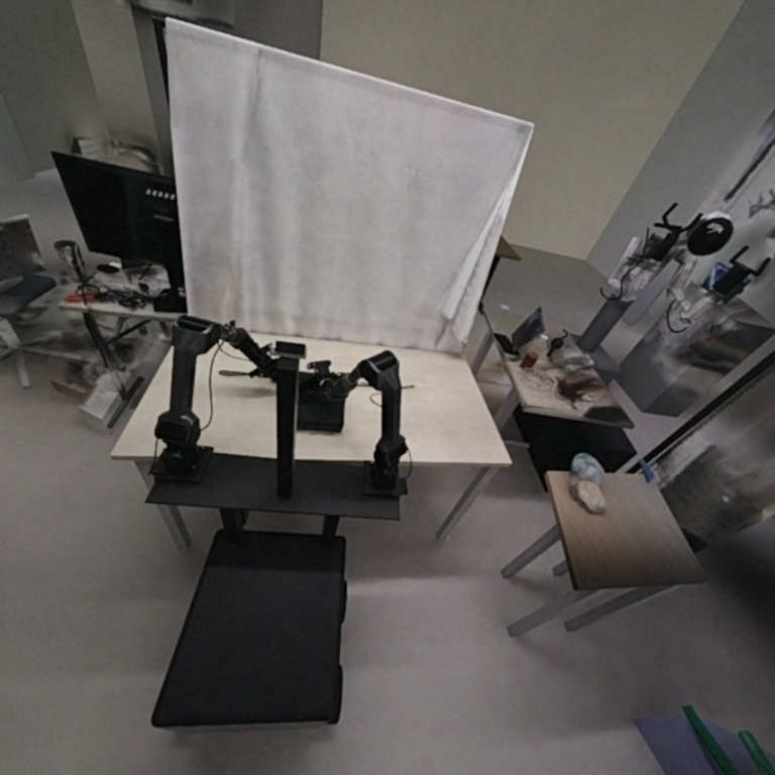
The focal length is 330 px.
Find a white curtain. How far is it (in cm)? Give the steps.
Position in the image: (257, 181)
Opposite edges: (174, 168), (469, 252)
Size in pixels = sqrt((469 - 174)**2 + (252 - 168)**2) = 307 px
Actual size ~ 111.8 cm
Depth = focal length * actual size / size in pixels = 330 * 111.8 / 307 = 120.2 cm
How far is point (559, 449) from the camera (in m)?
2.105
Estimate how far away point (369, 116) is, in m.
1.068
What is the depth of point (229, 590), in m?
0.981
